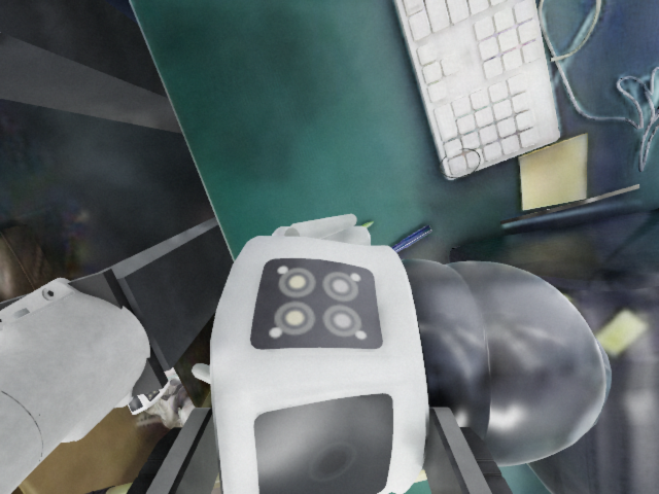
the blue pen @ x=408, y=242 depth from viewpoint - 370 mm
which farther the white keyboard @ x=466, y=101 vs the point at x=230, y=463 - the white keyboard @ x=466, y=101
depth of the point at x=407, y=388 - 93 mm
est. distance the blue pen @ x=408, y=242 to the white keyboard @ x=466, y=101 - 159 mm
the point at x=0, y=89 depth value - 428 mm
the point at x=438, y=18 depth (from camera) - 305 mm
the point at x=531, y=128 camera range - 329 mm
